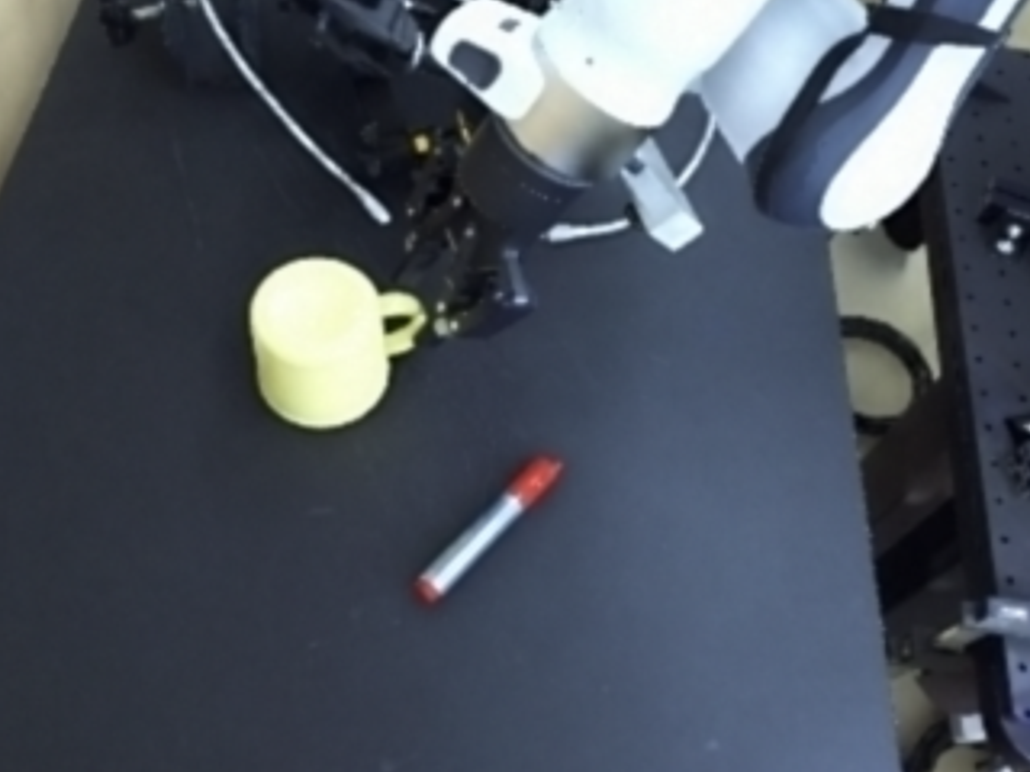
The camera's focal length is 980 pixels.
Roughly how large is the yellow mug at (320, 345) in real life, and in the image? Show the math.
Physical size ≈ 11.9 cm
Opposite edges: (285, 417), (357, 273)
Size in pixels = √((357 - 285)² + (417 - 273)²) = 161 px
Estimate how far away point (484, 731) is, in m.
0.609
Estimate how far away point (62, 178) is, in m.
0.812
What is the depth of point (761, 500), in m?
0.702
